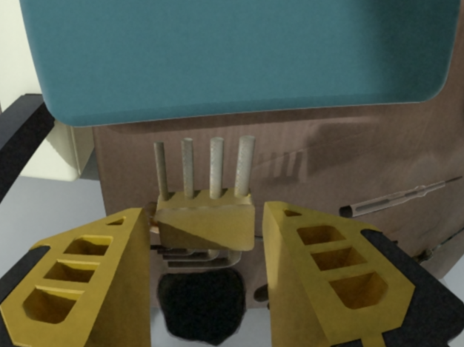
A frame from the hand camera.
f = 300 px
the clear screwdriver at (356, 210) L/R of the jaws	right
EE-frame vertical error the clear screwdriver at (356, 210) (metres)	down by 0.080
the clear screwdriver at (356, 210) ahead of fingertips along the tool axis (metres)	0.070
